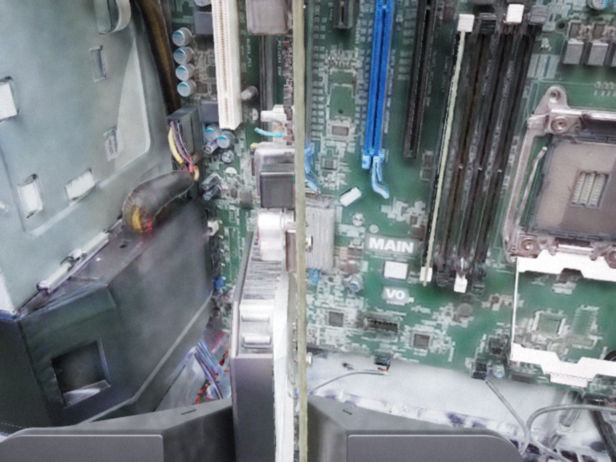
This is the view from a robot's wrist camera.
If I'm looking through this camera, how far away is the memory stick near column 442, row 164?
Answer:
I'd say 251 millimetres.
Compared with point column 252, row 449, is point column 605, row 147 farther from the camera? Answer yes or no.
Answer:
yes
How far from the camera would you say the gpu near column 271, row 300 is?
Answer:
The gpu near column 271, row 300 sits about 110 millimetres away.
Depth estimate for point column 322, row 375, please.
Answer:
About 394 millimetres.
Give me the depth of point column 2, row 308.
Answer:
201 millimetres.
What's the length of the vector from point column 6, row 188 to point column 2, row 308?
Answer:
Straight line: 47 millimetres.
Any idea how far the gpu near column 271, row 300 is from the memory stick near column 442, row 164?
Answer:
Estimated: 165 millimetres.
